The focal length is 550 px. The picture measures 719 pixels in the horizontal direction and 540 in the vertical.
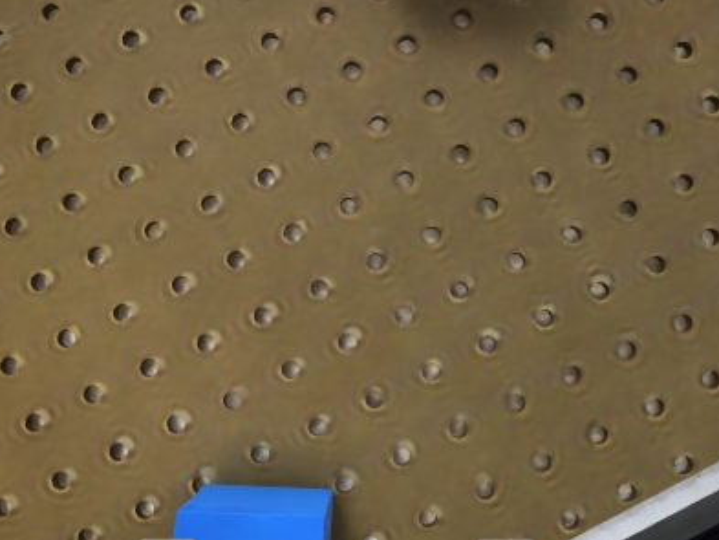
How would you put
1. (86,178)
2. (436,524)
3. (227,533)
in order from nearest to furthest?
(227,533) < (436,524) < (86,178)

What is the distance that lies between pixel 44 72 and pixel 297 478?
19.6 centimetres

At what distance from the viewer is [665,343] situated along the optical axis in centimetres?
21.7

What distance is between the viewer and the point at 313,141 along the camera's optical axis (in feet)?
0.760

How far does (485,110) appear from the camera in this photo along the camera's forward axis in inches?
9.06

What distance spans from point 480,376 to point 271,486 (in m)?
0.095

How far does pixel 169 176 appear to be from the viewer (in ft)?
0.763

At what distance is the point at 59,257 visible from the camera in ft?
0.757

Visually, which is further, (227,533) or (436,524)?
(436,524)

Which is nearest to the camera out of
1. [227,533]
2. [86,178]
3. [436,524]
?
[227,533]

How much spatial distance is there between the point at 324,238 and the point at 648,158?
0.137 m

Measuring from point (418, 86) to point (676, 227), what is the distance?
4.74 inches

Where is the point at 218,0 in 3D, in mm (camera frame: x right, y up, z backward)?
(-58, 111, -239)

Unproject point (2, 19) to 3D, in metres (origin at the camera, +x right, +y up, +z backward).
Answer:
(-0.147, 0.103, -0.242)

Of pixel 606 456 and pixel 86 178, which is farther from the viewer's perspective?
pixel 86 178

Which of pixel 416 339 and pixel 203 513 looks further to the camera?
pixel 416 339

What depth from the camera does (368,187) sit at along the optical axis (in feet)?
0.751

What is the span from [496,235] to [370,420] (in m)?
0.091

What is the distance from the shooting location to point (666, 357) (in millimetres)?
217

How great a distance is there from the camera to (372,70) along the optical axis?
0.767 ft

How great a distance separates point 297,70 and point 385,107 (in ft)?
0.129

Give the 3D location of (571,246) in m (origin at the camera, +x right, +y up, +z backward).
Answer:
(0.087, 0.009, -0.223)

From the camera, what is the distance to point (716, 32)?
9.05 inches
